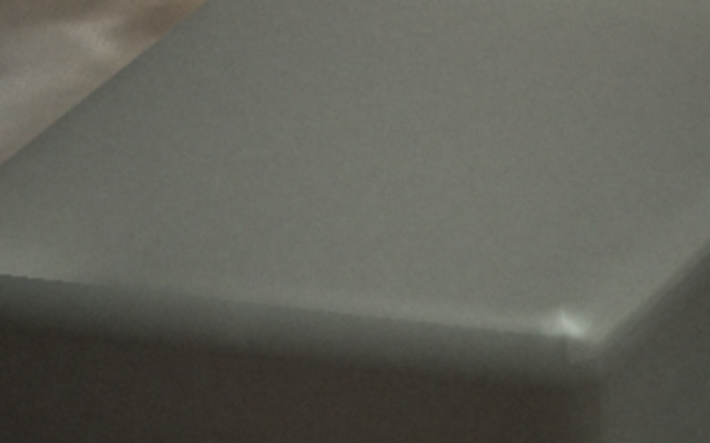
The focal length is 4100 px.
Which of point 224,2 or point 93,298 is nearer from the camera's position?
point 93,298

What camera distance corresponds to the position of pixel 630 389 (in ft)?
1.786

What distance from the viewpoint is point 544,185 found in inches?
22.03

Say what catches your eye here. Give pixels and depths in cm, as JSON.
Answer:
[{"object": "grey casting", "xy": [228, 310], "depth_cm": 54.5}]

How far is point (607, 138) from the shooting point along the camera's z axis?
22.33 inches

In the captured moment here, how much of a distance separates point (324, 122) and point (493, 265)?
0.134 ft

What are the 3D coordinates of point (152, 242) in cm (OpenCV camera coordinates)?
(-2.7, 0.3, 55.4)

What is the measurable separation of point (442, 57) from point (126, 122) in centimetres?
4.6

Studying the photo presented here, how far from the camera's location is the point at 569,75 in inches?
22.82

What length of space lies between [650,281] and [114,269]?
0.235 feet

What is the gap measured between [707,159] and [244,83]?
0.068m

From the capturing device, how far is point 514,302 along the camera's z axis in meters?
0.539

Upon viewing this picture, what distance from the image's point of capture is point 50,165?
0.569 meters

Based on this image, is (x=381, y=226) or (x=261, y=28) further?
(x=261, y=28)

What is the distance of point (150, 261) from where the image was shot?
1.806 feet

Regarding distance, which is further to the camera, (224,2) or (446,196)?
(224,2)

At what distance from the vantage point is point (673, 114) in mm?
571

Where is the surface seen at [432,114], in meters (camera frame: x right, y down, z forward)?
(0.011, -0.015, 0.574)
